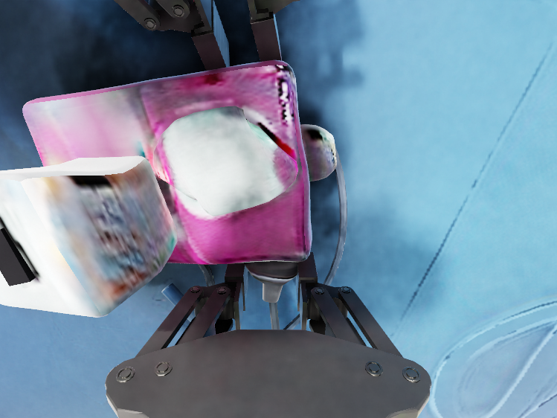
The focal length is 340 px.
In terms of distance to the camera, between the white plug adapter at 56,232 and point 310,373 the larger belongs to point 310,373.
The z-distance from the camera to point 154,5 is 10.9 cm.
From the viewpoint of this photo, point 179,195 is 12.8 cm away.
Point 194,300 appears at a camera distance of 12.8 cm.
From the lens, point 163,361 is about 9.9 cm away.
